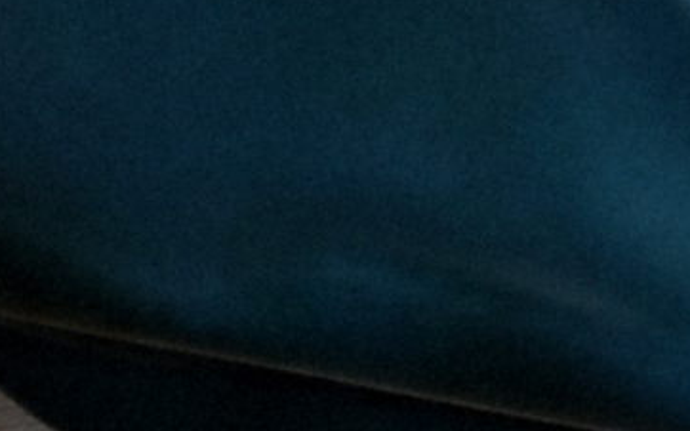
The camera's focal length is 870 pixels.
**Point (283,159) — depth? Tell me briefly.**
Around 11.3 cm.

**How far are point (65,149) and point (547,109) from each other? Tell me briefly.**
6.5 cm

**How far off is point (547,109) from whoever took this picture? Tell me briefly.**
Looks like 12.1 cm.

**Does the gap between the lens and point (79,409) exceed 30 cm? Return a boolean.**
False

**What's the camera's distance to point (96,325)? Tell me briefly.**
I'd say 10.5 cm.

